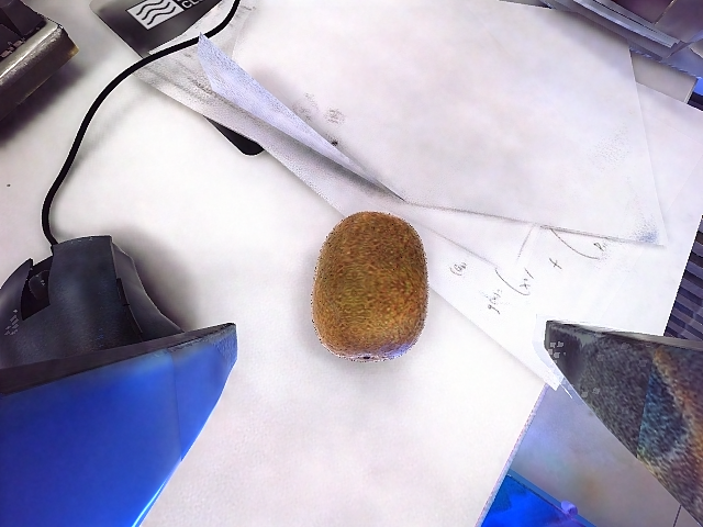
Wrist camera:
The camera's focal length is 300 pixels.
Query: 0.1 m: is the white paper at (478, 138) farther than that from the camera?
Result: yes
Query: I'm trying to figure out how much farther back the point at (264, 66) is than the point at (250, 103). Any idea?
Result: about 0.032 m
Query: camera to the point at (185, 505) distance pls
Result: about 0.137 m
